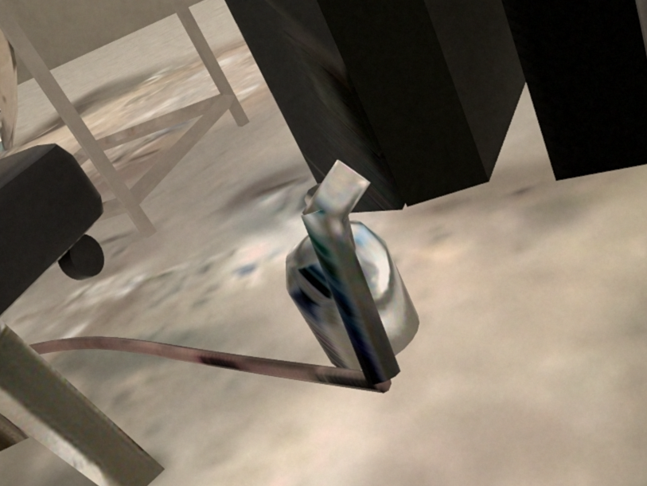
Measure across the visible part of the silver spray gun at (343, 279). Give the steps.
Physical size ≈ 17.0 cm
Endpoints: (311, 188), (381, 383)
Size in the image = √((381 - 311)² + (383 - 188)²) = 207 px
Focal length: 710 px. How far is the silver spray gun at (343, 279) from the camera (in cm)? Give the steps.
Distance from the camera = focal length · physical size / size in the image = 710 · 17.0 / 207 = 58.3 cm
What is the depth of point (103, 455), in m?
0.629
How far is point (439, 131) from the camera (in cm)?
86.0
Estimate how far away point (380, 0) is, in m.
0.774
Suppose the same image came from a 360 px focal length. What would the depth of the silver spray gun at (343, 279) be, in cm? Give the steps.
Distance from the camera = focal length · physical size / size in the image = 360 · 17.0 / 207 = 29.6 cm
